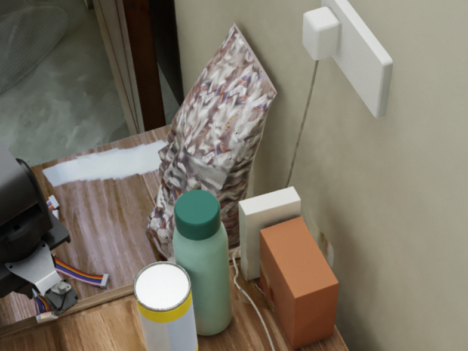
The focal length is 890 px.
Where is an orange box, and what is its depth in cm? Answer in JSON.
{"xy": [303, 300], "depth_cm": 91.7}
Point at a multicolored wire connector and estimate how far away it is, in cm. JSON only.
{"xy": [88, 279], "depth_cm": 129.4}
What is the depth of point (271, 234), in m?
0.963
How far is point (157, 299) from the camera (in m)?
0.890
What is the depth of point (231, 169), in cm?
112.2
